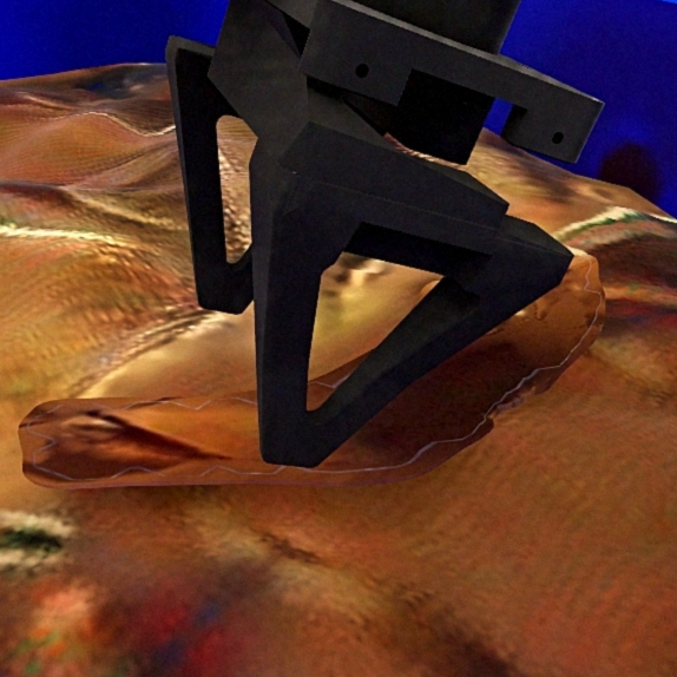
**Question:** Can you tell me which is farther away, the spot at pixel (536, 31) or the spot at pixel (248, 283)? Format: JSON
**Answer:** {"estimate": "spot at pixel (536, 31)"}

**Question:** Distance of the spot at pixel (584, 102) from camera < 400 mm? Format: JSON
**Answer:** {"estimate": true}

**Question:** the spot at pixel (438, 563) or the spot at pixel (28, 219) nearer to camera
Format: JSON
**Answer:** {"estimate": "spot at pixel (438, 563)"}

